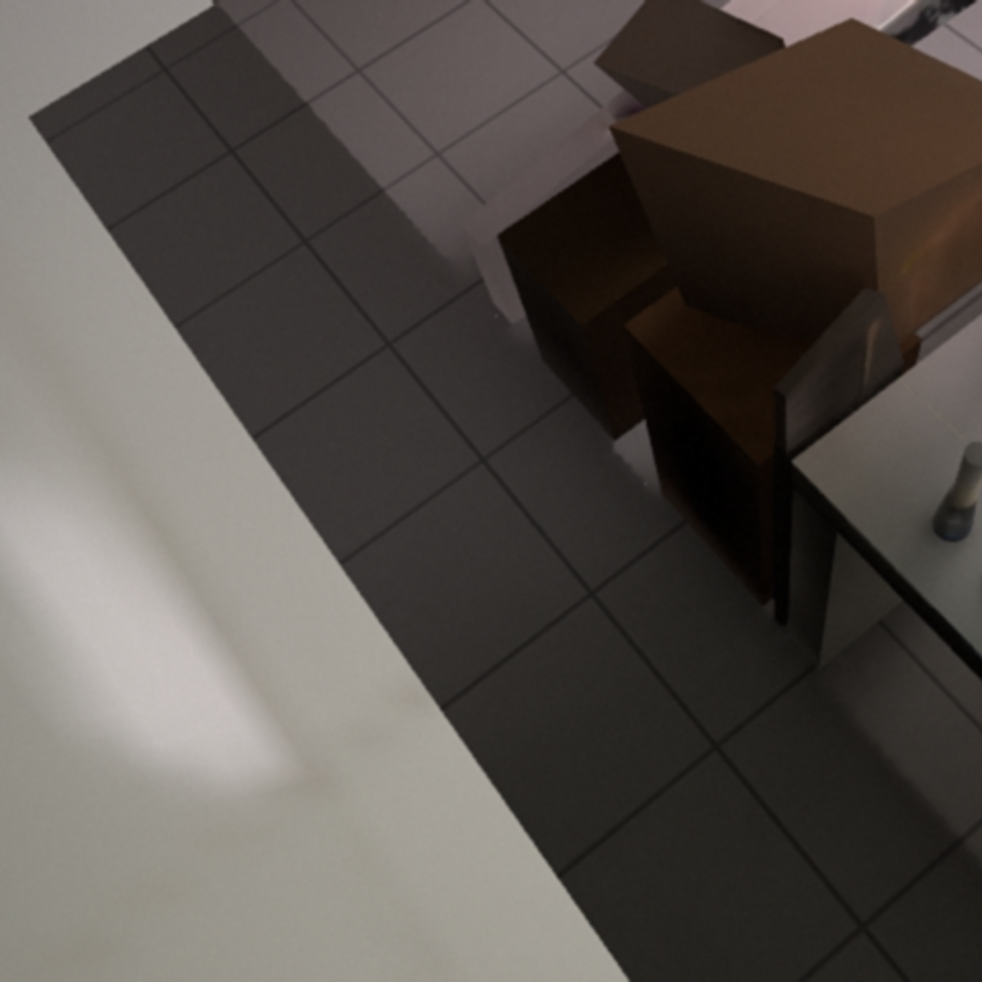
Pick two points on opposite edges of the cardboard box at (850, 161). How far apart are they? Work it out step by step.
Physical size ≈ 41.5 cm
Endpoints: (797, 41), (923, 325)
Apparent size = sqrt((923 - 797)^2 + (325 - 41)^2) = 311 px
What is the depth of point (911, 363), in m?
1.673
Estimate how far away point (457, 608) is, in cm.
222.4
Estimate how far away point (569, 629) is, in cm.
217.7
